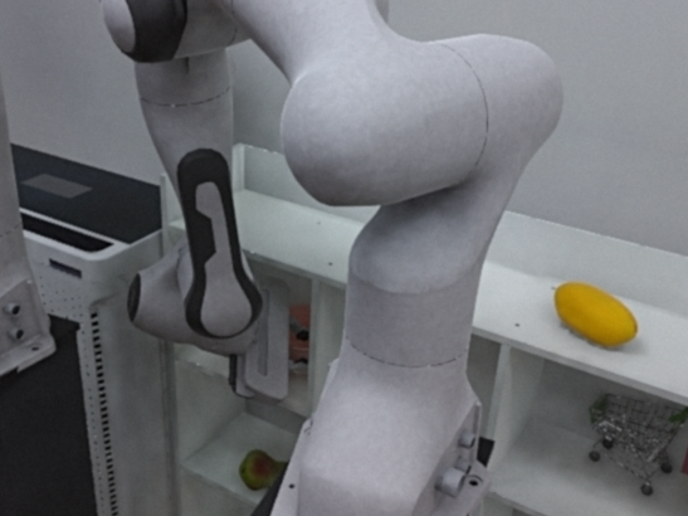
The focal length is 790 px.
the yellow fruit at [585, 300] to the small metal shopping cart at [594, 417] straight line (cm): 23.8
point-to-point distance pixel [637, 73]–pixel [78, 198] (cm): 88.7
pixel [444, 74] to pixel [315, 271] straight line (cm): 58.2
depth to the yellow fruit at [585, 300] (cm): 96.4
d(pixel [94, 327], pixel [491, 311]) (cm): 59.9
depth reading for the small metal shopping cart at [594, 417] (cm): 111.8
